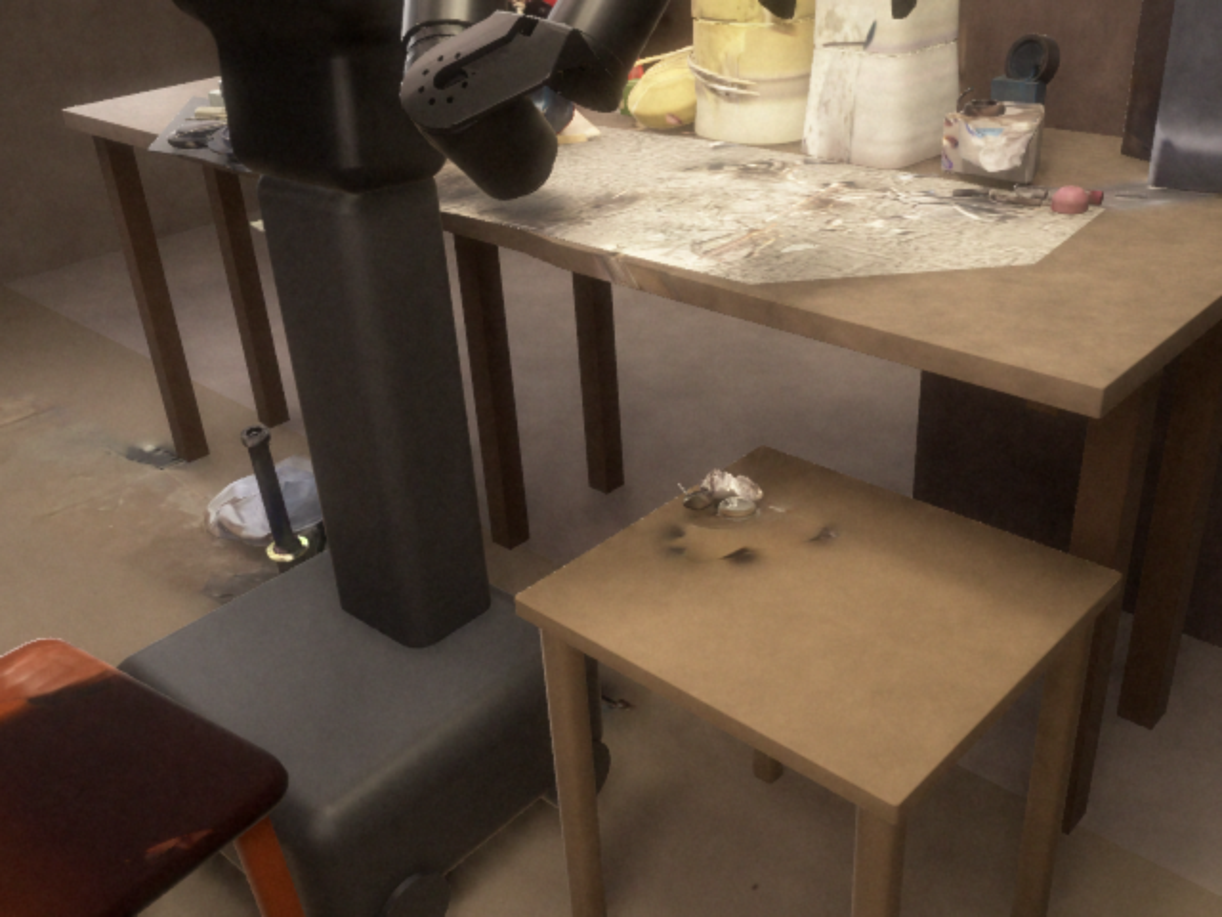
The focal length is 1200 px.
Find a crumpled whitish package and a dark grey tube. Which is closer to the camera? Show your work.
Crumpled whitish package: at (986, 149), depth: about 141.4 cm
Dark grey tube: at (260, 451), depth: about 184.6 cm
Compare the depths: 141.4 < 184.6
Answer: crumpled whitish package
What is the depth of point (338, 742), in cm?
134.4
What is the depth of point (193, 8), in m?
1.229
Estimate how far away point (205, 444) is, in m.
2.533
